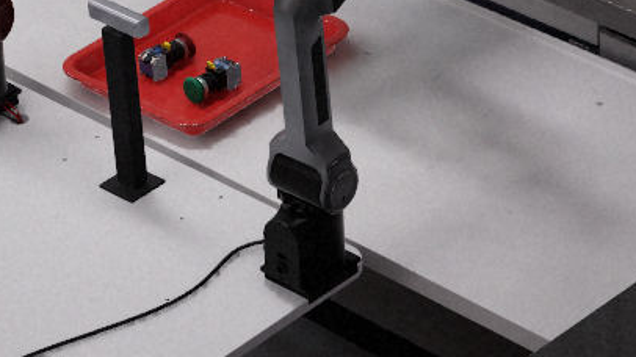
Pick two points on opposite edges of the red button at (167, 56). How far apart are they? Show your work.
Actual span ≈ 8.3 cm
Edges: (139, 70), (195, 44)
Apparent span = √((195 − 139)² + (70 − 44)²) = 62 px
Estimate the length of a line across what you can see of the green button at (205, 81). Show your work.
Actual span ≈ 8.3 cm
Edges: (183, 91), (241, 66)
Apparent span = √((241 − 183)² + (91 − 66)²) = 63 px
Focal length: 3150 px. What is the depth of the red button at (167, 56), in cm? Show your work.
Distance from the camera = focal length × actual span ÷ apparent span = 3150 × 8.3 ÷ 62 = 421.7 cm
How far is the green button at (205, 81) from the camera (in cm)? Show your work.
Distance from the camera = focal length × actual span ÷ apparent span = 3150 × 8.3 ÷ 63 = 415.0 cm
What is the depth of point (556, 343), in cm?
340.8
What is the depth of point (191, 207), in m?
3.854
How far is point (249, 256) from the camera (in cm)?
375.8
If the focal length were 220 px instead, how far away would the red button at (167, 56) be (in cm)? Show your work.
Distance from the camera = focal length × actual span ÷ apparent span = 220 × 8.3 ÷ 62 = 29.5 cm
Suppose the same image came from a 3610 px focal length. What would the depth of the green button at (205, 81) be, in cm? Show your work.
Distance from the camera = focal length × actual span ÷ apparent span = 3610 × 8.3 ÷ 63 = 475.6 cm
